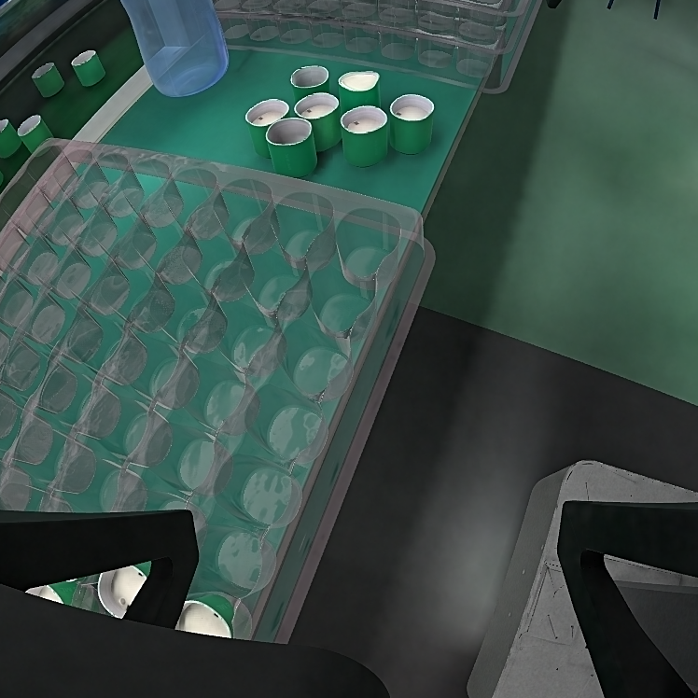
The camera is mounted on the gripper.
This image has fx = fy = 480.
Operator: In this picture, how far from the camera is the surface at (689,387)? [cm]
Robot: 97.0 cm from the camera.
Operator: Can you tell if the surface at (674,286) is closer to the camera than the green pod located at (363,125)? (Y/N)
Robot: N
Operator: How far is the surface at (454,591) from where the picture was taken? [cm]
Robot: It's 84.9 cm away.
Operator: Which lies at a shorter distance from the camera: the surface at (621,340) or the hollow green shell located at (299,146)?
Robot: I'd say the hollow green shell located at (299,146).
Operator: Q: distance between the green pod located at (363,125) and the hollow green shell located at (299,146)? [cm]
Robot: Estimated: 5.0 cm.
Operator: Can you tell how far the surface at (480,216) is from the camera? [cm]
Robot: Somewhere near 120.8 cm.
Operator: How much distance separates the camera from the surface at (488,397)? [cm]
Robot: Somewhere near 100.4 cm.
